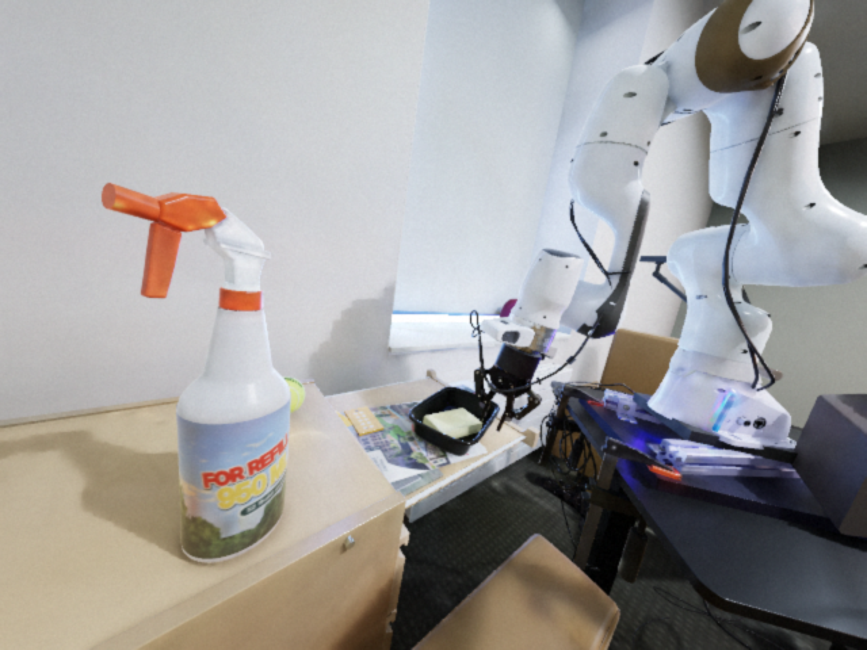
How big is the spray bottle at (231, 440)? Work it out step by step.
True span ≈ 22.6 cm
Edge pixels: (226, 560), (238, 311)
Span in the image = √((238 - 226)² + (560 - 311)²) = 249 px
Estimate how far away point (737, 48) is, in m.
0.311
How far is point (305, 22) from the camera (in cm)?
52.4
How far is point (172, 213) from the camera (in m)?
0.168
